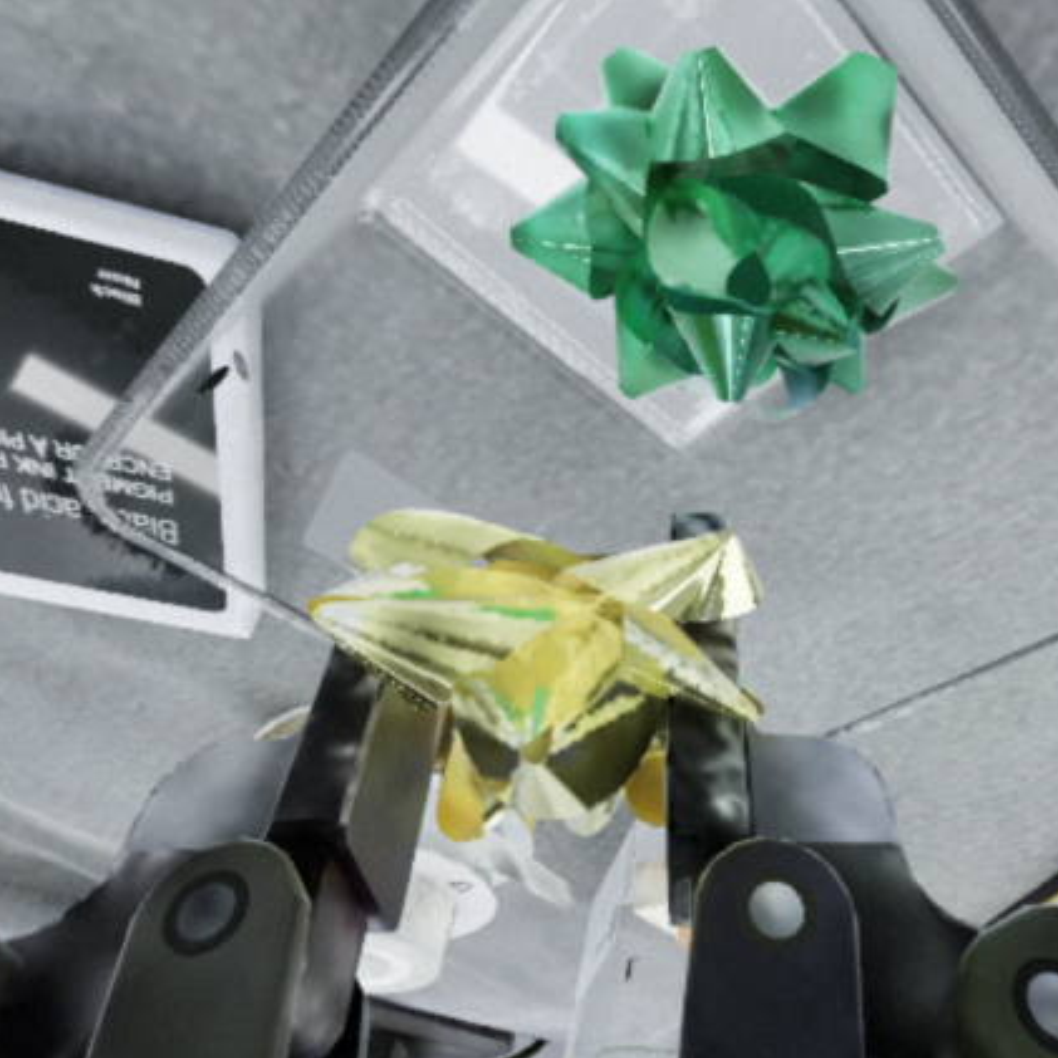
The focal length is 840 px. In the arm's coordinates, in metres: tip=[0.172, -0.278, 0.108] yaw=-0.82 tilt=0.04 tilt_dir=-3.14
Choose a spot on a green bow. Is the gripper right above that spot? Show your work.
Green bow: pixel (765, 277)
Going straight down, the gripper lands at: (603, 280)
Gap right in the picture ≈ 0.029 m
Gap up in the picture ≈ 0.009 m
Picture right, in the arm's axes = (cos(yaw), sin(yaw)) = (cos(-0.82), sin(-0.82)) = (0.682, -0.731)
Picture up, in the arm's axes = (-sin(yaw), cos(yaw)) = (0.731, 0.682)
Move = gap right · picture right + gap up · picture up = 0.029 · (0.682, -0.731) + 0.009 · (0.731, 0.682) = (0.026, -0.015) m
Target = tip + move = (0.172, -0.278) + (0.026, -0.015) = (0.198, -0.293) m
Distance to move = √(0.026² + (-0.015)²) = 0.030 m
Lined up (within 0.02 m)? 0.030 ≥ 0.02, so no
